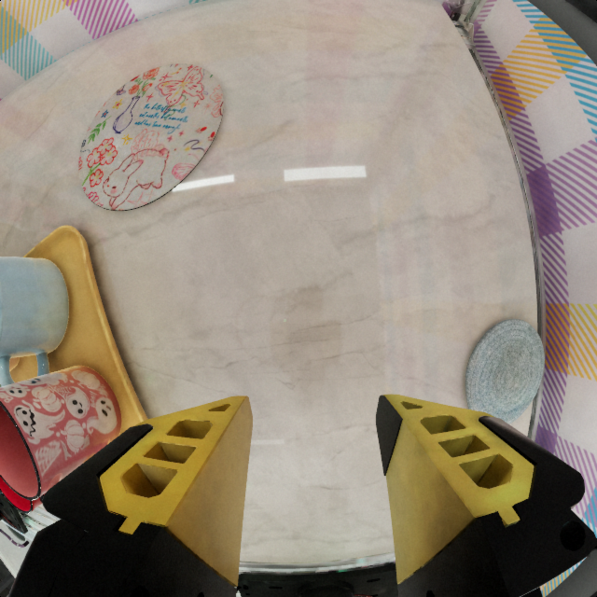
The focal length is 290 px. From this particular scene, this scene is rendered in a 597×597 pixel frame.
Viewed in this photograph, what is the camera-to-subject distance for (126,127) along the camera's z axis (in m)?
0.232

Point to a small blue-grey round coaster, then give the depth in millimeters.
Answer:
[517,349], 222 millimeters

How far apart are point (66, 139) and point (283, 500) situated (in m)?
0.470

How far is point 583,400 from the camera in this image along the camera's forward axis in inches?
8.17

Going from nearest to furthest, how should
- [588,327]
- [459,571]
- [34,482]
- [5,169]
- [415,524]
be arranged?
[459,571]
[415,524]
[34,482]
[588,327]
[5,169]

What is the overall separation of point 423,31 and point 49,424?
546 mm

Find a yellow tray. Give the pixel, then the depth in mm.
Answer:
(88,346), 227 mm

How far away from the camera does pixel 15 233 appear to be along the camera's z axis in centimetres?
23.6

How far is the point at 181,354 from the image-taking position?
0.232m

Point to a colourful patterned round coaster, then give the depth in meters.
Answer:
(148,134), 0.231 meters

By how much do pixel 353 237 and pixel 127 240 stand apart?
0.667 feet

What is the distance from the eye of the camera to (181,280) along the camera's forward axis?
23.2 cm

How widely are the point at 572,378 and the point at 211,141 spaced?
47.7cm

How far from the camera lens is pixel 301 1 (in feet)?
0.759

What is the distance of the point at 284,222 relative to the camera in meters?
0.231

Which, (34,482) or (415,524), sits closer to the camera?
(415,524)

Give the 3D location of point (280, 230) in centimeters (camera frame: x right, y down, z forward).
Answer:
(-1.5, -5.5, 23.1)

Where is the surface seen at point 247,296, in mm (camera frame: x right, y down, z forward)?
(-41, -2, 232)

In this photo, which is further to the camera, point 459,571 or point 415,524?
point 415,524

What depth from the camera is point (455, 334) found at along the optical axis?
229 millimetres
